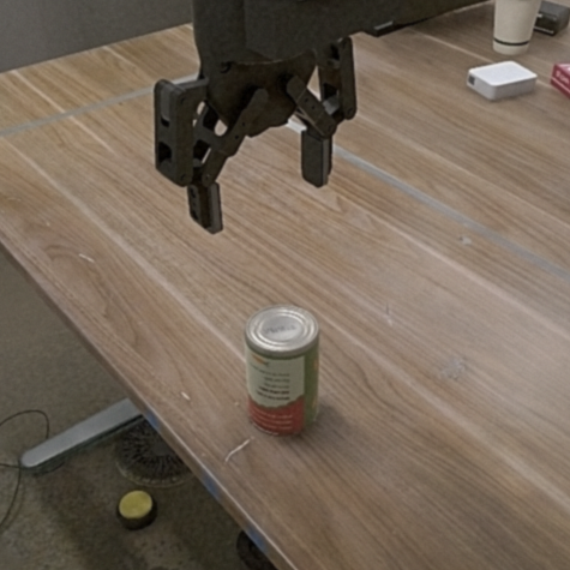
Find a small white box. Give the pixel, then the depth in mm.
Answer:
(496,83), 1383 mm

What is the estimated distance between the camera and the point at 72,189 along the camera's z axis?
109.8 centimetres

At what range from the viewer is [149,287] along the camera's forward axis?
921 millimetres

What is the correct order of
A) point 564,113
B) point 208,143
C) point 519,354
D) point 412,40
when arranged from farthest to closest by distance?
point 412,40
point 564,113
point 519,354
point 208,143

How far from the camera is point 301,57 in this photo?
52.5 cm

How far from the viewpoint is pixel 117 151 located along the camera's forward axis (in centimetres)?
118.1

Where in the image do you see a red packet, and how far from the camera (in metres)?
(569, 79), 1.384 metres

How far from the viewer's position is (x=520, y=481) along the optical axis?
2.277ft

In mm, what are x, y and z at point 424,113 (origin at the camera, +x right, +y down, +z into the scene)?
(210, -258, 1267)

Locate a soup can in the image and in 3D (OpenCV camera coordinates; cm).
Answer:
(286,354), at (0.1, 5.8, 67.9)

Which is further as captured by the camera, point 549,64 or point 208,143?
point 549,64

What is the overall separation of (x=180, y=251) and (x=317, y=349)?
0.329 meters

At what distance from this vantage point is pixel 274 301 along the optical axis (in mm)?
898

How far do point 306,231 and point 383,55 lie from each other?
665mm

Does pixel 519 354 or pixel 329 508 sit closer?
pixel 329 508

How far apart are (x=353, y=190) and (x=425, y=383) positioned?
0.370 meters

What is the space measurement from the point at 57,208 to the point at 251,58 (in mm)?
643

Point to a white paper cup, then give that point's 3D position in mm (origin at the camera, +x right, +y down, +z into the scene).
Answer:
(521,1), at (413, -493, 1487)

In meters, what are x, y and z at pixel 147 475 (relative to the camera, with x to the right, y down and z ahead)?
(-0.305, 0.422, 1.789)

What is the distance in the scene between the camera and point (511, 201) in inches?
41.79

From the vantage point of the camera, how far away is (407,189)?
108.8 cm
